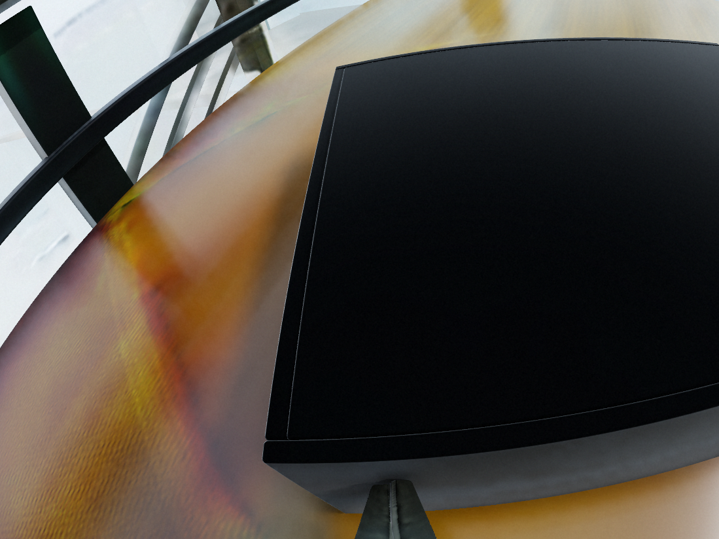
Q1. Up or down, going by the wrist camera, to point the end effector at the black box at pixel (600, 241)?
A1. I'd say up.

Q2. Would you say the black box is left or right of the gripper?
A2. Right, that's it.

Q3. Does the spot at pixel (237, 410) lie on the left-hand or right-hand side of the gripper?
A3. Left, no doubt.

Q4. In the left-right direction, how far is the spot at pixel (264, 267) from the fingers? Roughly is fine.
A4. 6 cm to the left, approximately.

